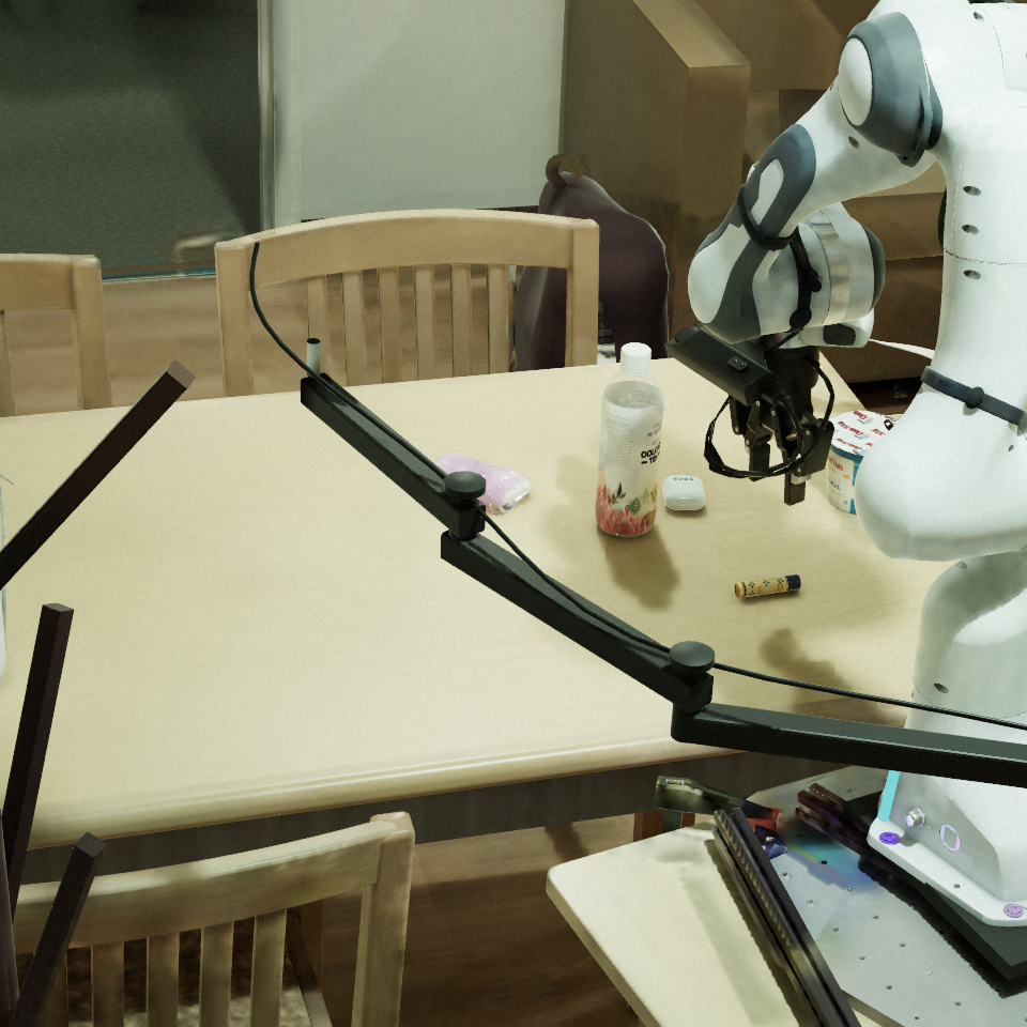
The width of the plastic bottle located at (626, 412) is 0.06 m.
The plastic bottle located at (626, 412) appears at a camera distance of 2.75 m.
